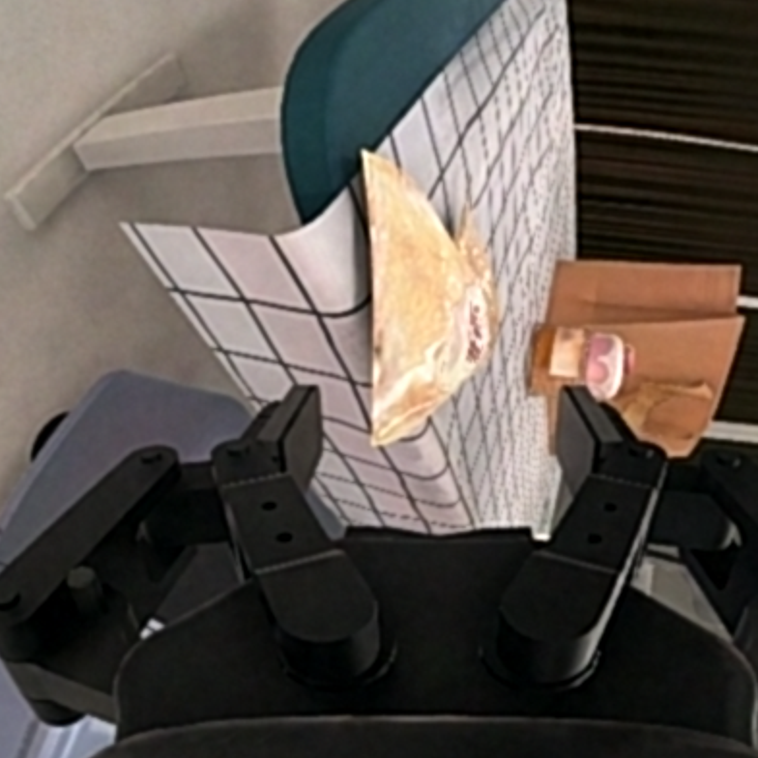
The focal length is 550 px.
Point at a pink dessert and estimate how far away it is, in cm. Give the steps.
Pixel: (621, 358)
Edge pixels: (604, 398), (613, 334)
Span in the image = √((613 - 604)² + (398 - 334)²) = 65 px
Physical span ≈ 7.0 cm
Distance = focal length · physical span / span in the image = 550 · 7.0 / 65 = 59.2 cm
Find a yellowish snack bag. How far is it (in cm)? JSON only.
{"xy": [434, 352], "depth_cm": 22.1}
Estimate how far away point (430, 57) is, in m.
0.257
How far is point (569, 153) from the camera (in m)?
0.832
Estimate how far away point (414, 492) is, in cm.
34.1
